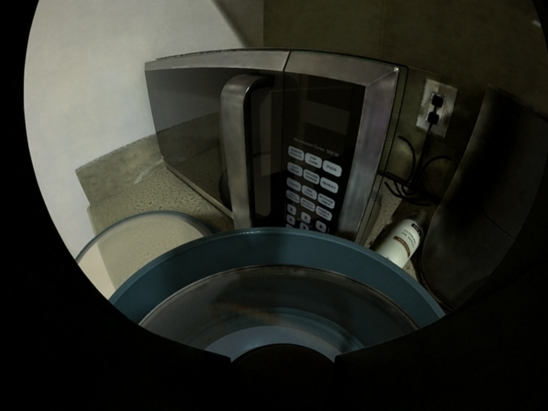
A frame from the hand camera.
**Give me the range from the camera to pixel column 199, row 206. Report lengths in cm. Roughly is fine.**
44

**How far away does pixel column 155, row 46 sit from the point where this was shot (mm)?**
387

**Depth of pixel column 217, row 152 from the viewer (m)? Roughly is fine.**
0.30

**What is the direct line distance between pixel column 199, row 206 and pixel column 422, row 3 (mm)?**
625

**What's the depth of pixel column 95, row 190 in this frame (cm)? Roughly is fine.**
42

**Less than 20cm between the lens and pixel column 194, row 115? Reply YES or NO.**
NO

